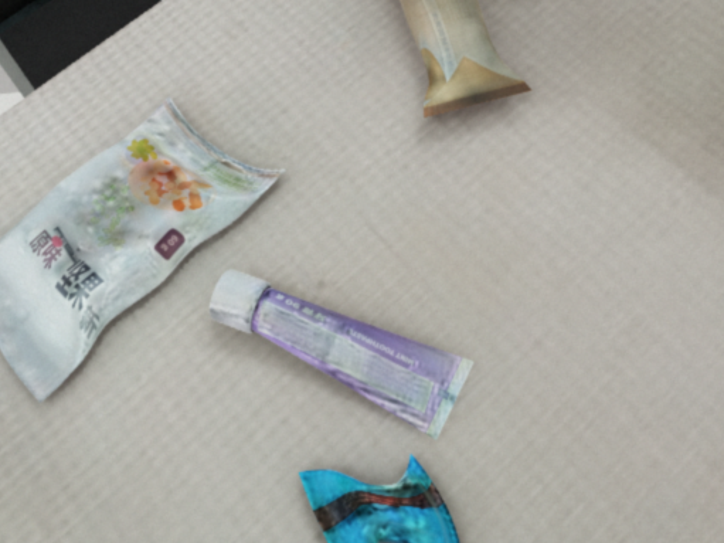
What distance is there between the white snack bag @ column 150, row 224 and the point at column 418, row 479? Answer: 235mm
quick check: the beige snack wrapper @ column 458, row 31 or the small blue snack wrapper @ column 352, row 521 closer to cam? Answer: the small blue snack wrapper
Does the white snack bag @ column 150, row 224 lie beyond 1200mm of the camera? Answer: no
